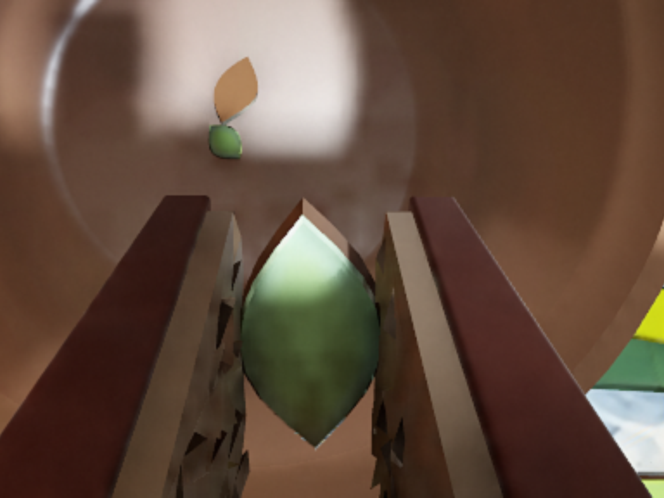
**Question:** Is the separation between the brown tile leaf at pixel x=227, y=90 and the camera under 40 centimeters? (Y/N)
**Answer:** Y

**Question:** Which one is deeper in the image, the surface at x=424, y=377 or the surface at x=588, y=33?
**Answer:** surface at x=588, y=33

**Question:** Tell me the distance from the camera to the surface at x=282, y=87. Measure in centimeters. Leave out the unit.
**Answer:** 26.5

